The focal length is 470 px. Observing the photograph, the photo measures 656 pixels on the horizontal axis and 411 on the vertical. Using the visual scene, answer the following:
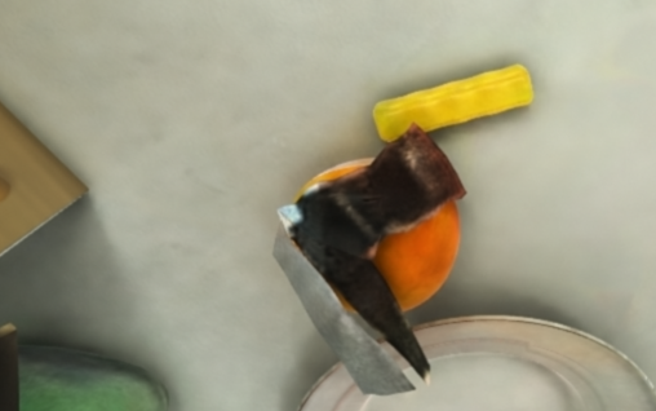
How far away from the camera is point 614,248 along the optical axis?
6.87 inches

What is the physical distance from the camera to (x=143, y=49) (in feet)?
0.540

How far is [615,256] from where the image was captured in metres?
0.176

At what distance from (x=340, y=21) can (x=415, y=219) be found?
70 millimetres

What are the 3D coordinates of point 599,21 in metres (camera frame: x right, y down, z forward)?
(0.091, -0.061, 0.135)

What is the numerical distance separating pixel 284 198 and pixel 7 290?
12.6 cm

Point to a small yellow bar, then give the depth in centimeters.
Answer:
[465, 102], 14.4 centimeters

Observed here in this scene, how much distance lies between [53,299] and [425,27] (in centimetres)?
18.9

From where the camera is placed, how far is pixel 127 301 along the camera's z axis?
219 millimetres

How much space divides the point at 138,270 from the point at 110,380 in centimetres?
4.6

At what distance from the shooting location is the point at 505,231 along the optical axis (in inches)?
7.00

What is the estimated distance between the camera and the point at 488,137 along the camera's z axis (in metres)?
0.160

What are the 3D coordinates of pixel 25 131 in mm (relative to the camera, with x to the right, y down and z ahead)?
(-105, -29, 183)

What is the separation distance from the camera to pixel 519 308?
19.4cm

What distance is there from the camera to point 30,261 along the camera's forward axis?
0.706 feet

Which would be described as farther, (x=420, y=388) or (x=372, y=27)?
(x=420, y=388)
